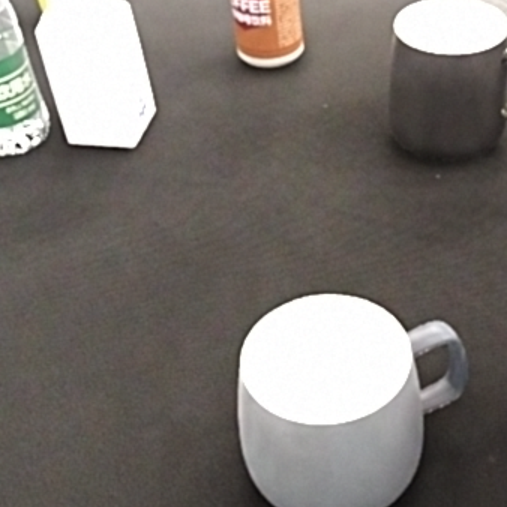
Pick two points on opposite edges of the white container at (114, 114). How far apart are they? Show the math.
Physical size: about 7.2 cm
Opposite edges: (48, 71), (139, 46)
Apparent size = sqrt((139 - 48)^2 + (71 - 46)^2) = 94 px
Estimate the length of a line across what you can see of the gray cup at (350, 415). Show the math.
Physical size: about 9.3 cm
Opposite edges: (240, 385), (422, 435)
Apparent size = sqrt((422 - 240)^2 + (435 - 385)^2) = 189 px
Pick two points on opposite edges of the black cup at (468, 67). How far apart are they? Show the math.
Physical size: about 12.0 cm
Opposite edges: (460, 158), (474, 1)
Apparent size = sqrt((474 - 460)^2 + (158 - 1)^2) = 158 px
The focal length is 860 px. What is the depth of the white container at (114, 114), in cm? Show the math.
Distance from the camera = focal length * physical size / apparent size = 860 * 7.2 / 94 = 65.9 cm
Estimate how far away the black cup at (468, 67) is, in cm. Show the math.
Distance from the camera = focal length * physical size / apparent size = 860 * 12.0 / 158 = 65.3 cm
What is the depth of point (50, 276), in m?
0.572
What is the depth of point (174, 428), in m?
0.480
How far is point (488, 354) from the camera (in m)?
0.514
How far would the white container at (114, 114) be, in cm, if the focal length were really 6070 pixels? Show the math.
Distance from the camera = focal length * physical size / apparent size = 6070 * 7.2 / 94 = 464.9 cm
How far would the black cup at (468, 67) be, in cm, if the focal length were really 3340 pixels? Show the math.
Distance from the camera = focal length * physical size / apparent size = 3340 * 12.0 / 158 = 253.7 cm
